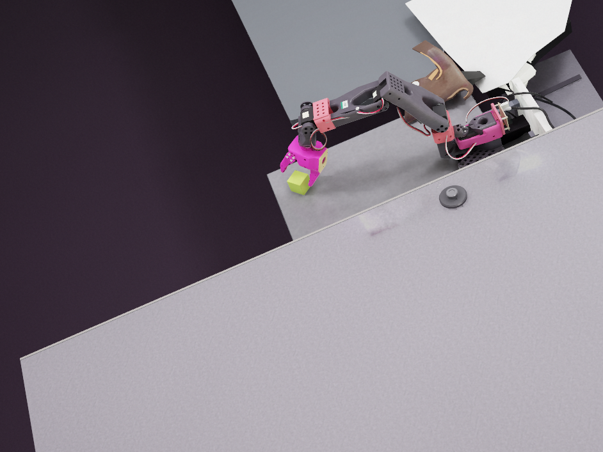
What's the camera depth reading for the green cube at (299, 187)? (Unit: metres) 2.22
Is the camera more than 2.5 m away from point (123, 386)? Nope
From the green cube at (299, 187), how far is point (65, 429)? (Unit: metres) 0.70
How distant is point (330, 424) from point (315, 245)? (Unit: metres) 0.31
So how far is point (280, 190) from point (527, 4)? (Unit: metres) 0.69
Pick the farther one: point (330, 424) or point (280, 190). point (280, 190)
